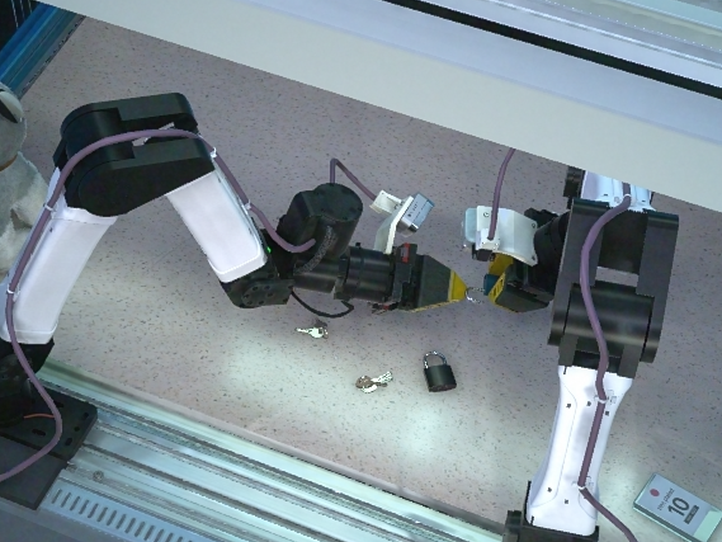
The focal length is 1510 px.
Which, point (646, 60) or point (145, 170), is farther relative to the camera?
point (145, 170)

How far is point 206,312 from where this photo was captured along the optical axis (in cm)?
175.4

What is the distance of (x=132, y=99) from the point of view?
1.419m

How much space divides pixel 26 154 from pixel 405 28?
133.4 cm

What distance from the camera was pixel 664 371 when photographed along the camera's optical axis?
172.6 centimetres

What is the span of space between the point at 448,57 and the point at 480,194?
1.257 metres

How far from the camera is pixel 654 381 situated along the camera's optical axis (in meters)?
1.716

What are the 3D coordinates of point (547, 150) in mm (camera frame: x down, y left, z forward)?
(-52, -80, 648)

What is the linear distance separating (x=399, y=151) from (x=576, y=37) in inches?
50.97

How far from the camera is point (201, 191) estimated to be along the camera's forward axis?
1.443m

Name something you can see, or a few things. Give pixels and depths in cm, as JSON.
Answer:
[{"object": "black padlock", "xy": [442, 381], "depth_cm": 168.8}]

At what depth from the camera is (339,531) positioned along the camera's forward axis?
1.578 m

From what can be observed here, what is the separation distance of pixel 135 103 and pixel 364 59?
2.619ft

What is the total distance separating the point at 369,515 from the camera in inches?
62.67

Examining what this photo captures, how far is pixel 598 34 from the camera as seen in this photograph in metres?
0.632

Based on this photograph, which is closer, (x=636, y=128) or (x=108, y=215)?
(x=636, y=128)

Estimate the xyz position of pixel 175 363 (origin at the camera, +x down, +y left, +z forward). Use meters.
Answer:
(0.105, 0.210, 1.706)
